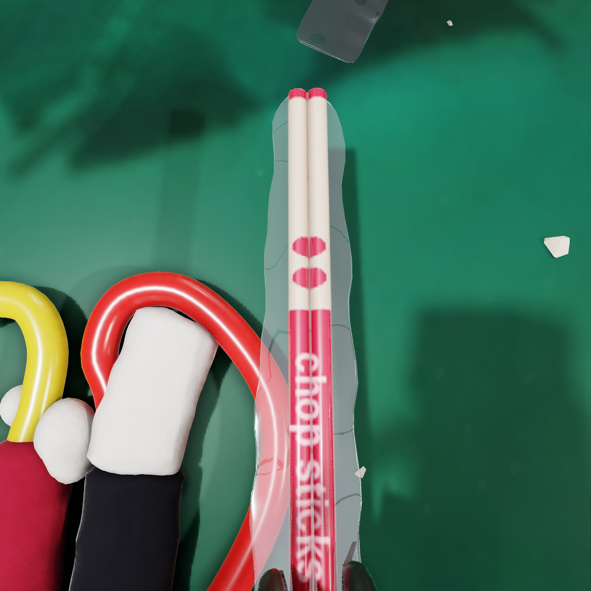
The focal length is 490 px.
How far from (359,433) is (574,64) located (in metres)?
0.138

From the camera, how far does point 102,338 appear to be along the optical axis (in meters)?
0.128

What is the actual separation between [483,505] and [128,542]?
0.095 m

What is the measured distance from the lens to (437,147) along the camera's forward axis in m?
0.154

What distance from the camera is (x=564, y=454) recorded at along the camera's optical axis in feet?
0.460

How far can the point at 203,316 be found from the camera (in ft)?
0.424

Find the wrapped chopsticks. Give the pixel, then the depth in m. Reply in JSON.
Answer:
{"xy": [304, 412], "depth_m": 0.099}

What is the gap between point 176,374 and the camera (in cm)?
12.3

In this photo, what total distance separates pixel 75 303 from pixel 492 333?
124 mm

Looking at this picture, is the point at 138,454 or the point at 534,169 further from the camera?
the point at 534,169

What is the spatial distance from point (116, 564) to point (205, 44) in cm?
15.2

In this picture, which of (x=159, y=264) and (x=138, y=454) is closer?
(x=138, y=454)

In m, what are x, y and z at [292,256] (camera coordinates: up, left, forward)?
(0.009, 0.001, 0.107)

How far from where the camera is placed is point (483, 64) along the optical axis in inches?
6.25

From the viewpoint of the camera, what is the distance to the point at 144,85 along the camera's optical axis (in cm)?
15.5

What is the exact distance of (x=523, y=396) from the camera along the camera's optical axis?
14.2 centimetres

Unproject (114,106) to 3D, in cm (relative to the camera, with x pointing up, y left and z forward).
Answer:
(5.9, 5.7, 15.4)
